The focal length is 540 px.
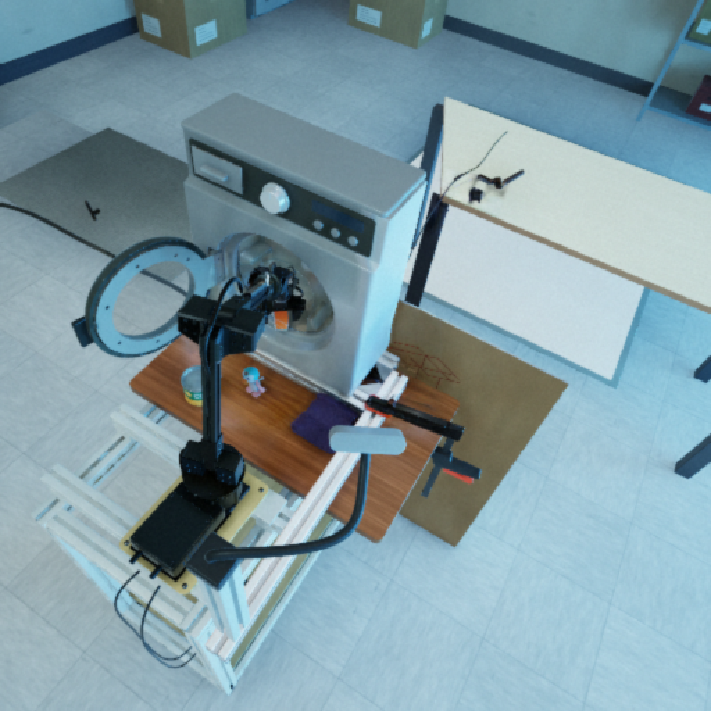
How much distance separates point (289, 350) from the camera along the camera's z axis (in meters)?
1.11

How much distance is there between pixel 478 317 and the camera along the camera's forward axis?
7.852ft

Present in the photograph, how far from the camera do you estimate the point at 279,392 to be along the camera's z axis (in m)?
1.15

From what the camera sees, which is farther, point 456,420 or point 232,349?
point 456,420

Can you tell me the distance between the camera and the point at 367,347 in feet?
3.40

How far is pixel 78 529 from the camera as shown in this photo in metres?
0.95

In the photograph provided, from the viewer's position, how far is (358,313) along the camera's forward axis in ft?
3.03

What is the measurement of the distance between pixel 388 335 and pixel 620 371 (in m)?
1.54

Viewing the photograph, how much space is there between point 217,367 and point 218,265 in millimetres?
385

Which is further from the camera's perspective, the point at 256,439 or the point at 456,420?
the point at 456,420

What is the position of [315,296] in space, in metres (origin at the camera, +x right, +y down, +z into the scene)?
(-0.083, -0.124, 1.137)

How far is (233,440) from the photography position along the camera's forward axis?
1.07 meters

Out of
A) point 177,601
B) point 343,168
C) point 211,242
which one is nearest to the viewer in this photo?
point 343,168

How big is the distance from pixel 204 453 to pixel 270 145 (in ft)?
1.61

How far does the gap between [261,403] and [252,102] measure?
0.57 m

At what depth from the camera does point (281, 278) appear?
35.74 inches

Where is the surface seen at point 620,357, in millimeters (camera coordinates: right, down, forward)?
(1135, 9, 2330)

